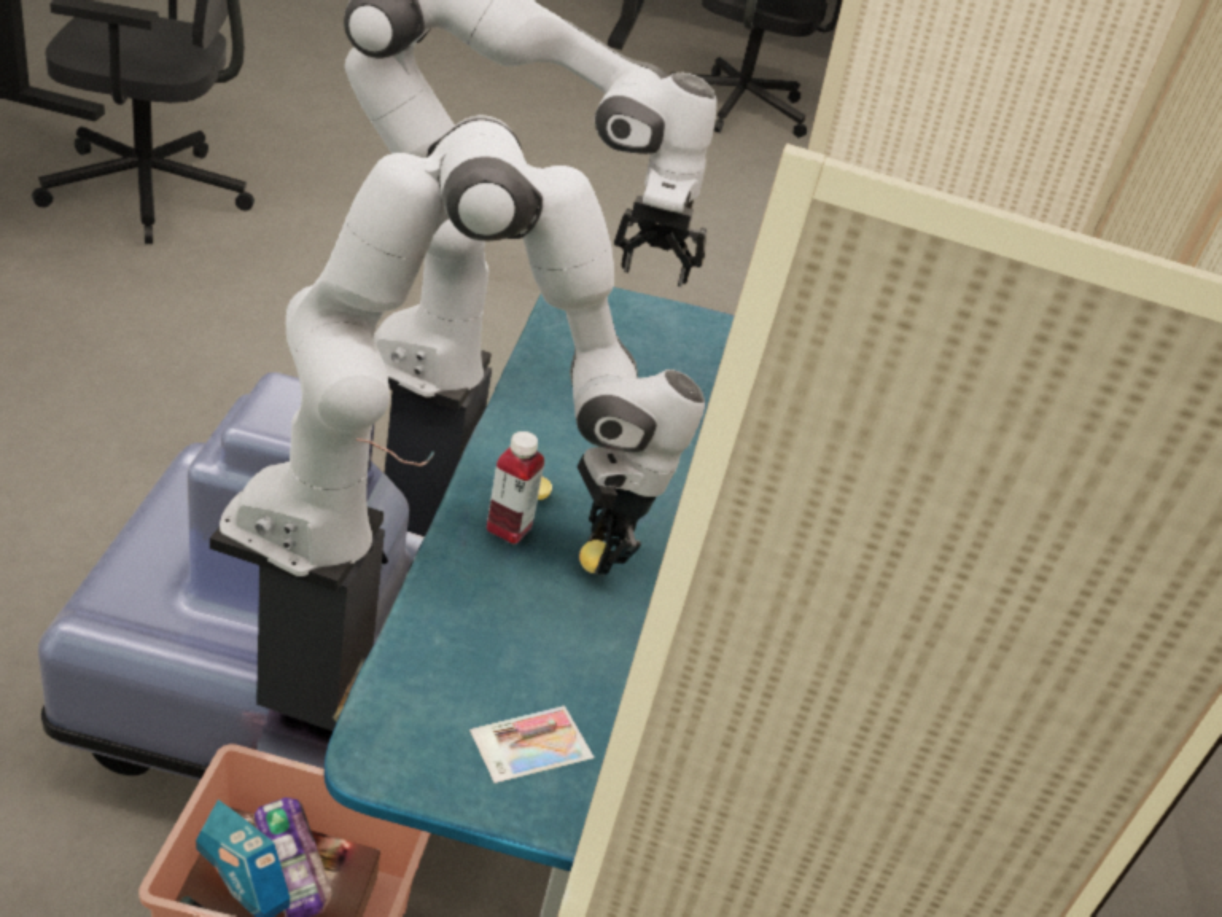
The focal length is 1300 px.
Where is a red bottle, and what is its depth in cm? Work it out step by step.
Position in the image: (516, 515)
Edges: (491, 491), (537, 499)
Span in pixels = sqrt((537 - 491)^2 + (499 - 491)^2) = 47 px
True span ≈ 7.4 cm
Distance from the camera = focal length * true span / span in pixels = 1300 * 7.4 / 47 = 204.7 cm
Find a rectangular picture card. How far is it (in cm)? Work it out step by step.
Position in the image: (529, 733)
Edges: (482, 756), (578, 731)
Span in pixels = sqrt((578 - 482)^2 + (756 - 731)^2) = 99 px
True span ≈ 14.0 cm
Distance from the camera = focal length * true span / span in pixels = 1300 * 14.0 / 99 = 183.8 cm
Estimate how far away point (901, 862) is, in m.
1.40
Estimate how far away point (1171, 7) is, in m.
2.25
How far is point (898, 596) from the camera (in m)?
1.19
